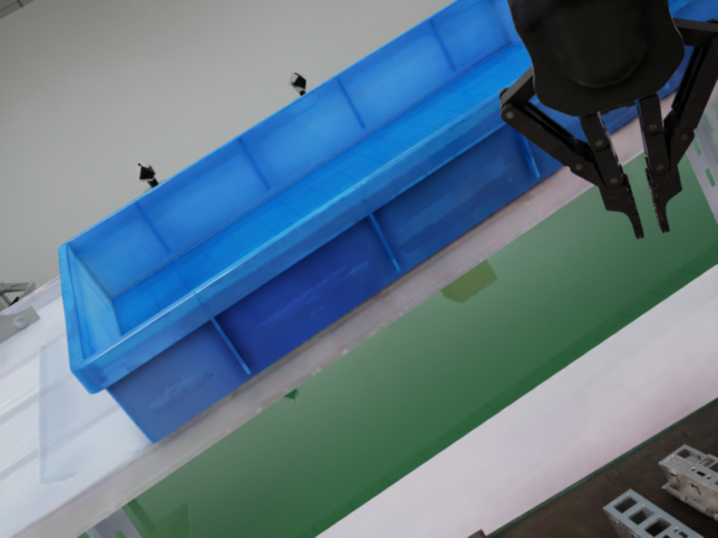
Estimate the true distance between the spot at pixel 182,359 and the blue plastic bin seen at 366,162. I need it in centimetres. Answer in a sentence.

A straight line from the spot at pixel 182,359 to the blue plastic bin seen at 366,162 would be 35.3 centimeters long.

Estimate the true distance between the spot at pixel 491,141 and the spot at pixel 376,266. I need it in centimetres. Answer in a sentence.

A straight line from the spot at pixel 491,141 to the spot at pixel 376,266 would be 11.9 centimeters long.

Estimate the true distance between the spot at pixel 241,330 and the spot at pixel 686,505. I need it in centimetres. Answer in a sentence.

A straight line from the spot at pixel 241,330 to the spot at pixel 686,505 would be 34.9 centimeters long.

